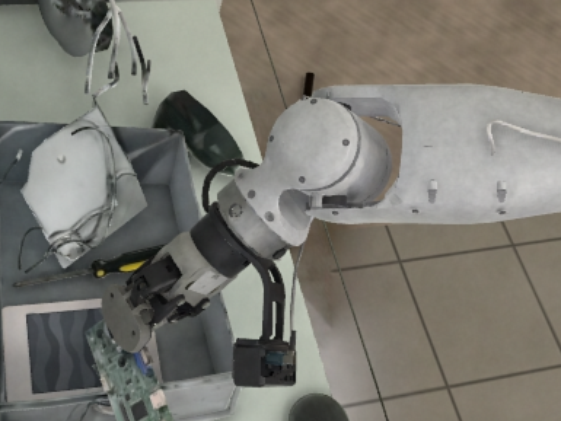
(1) Is the camera more than 0.7 metres away from the yellow black screwdriver located at (139, 255)? Write 1 for yes and 0 for no.
Solution: 1
(2) Am I right that the spot at (163, 206) is closer to the camera than the green circuit board located at (143, 411), or not? Write 1 for yes and 0 for no.
Solution: 0
(3) If you measured straight from the green circuit board located at (143, 411) to the yellow black screwdriver located at (139, 255) with a ruler, what would you get? Answer in metres.
Solution: 0.250 metres
(4) For the spot at (72, 209) and the spot at (245, 195), which is farther from the camera?
Solution: the spot at (72, 209)
(5) Let me check the distance from the spot at (163, 206) to the spot at (72, 209). Answer in metres.
Solution: 0.129 metres
(6) Which sits closer to the camera, the spot at (343, 169) or the spot at (217, 328), in this frame?
Solution: the spot at (343, 169)
(7) How far from the camera would you say the spot at (182, 149) is? Answer in metres.
Solution: 0.965 metres
(8) The spot at (496, 134) — depth? Answer in metres.
Solution: 0.630 metres
